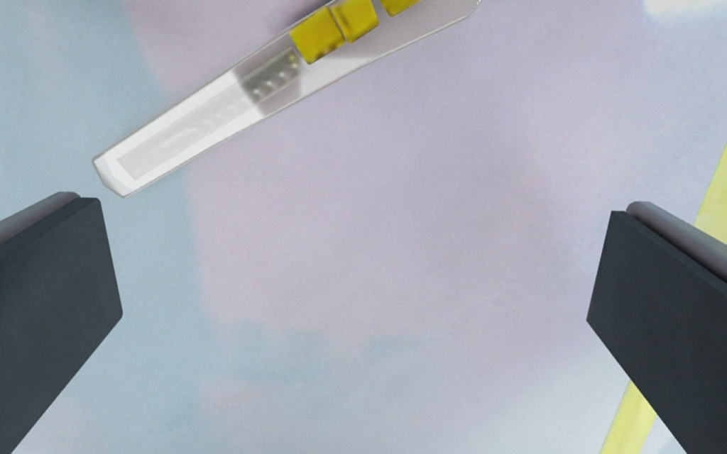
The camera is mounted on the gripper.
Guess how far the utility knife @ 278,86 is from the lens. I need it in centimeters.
14.8 cm.
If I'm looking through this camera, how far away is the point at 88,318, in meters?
0.072 m.
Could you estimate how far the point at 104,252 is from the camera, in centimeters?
7.6 cm.
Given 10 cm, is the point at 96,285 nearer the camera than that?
Yep.
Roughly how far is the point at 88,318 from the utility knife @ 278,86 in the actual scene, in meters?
0.096 m.
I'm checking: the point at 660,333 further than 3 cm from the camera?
Yep.
